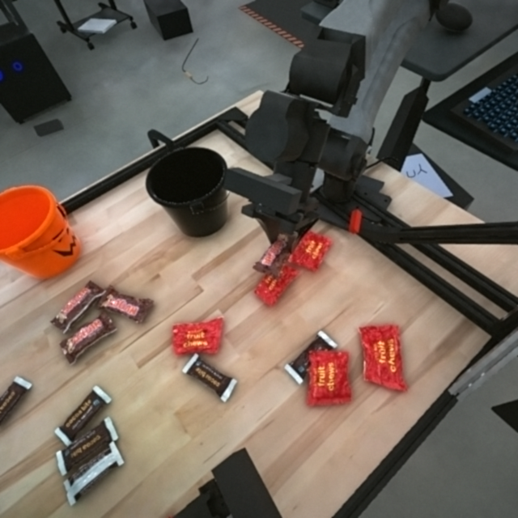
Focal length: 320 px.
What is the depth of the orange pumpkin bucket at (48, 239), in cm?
59.1
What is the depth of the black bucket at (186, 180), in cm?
59.4
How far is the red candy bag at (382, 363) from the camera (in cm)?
45.9
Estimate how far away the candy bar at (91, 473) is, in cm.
42.2
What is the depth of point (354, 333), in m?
0.504
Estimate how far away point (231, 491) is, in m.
0.262
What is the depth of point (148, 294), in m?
0.580
